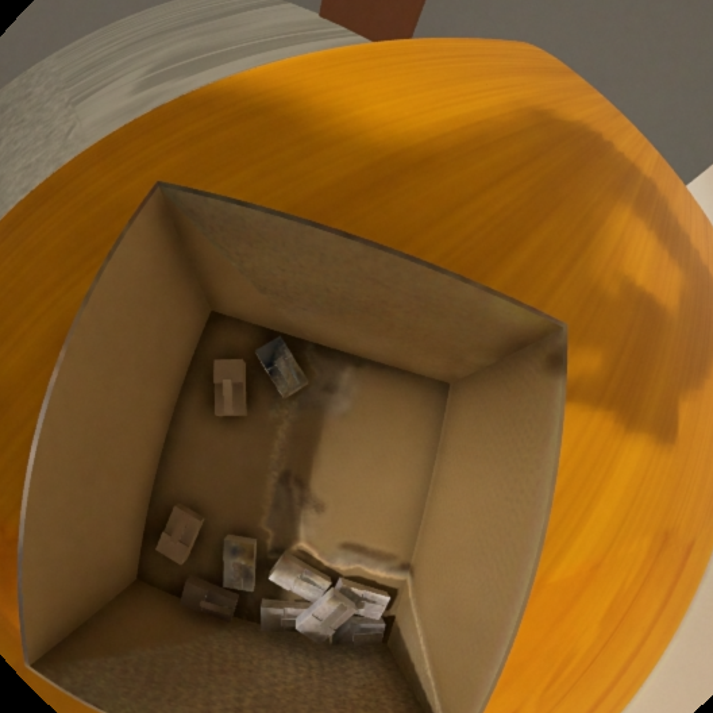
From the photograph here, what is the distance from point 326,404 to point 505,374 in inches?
2.79

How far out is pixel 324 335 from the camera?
129 millimetres

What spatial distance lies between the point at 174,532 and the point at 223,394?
57 mm

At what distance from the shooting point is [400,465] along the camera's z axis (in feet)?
0.437

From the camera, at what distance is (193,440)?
0.121m

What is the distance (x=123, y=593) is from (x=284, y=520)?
0.076 metres

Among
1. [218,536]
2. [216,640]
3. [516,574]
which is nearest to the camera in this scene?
[516,574]

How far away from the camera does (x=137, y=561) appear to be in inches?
3.94

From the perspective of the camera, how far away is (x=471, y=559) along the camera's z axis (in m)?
0.082

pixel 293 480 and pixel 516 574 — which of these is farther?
pixel 293 480

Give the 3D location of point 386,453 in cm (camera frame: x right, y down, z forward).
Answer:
(1.2, 4.0, 13.4)

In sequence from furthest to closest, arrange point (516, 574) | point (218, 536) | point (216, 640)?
point (218, 536) → point (216, 640) → point (516, 574)

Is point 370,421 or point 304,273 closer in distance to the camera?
point 304,273

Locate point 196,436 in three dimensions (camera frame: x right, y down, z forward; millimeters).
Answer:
(-64, 32, 122)

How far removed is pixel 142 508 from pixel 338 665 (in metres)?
0.095

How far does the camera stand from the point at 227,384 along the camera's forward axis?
4.71 inches

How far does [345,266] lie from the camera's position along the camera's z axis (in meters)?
0.080

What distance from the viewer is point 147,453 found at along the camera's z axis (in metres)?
0.104

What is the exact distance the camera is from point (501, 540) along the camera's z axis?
7.3 cm

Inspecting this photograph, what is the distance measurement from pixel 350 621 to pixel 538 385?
11.4 cm

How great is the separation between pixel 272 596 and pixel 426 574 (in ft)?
0.204

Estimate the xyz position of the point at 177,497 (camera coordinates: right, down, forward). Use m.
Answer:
(-0.072, 0.057, 0.114)

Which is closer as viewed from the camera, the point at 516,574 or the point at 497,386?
the point at 516,574
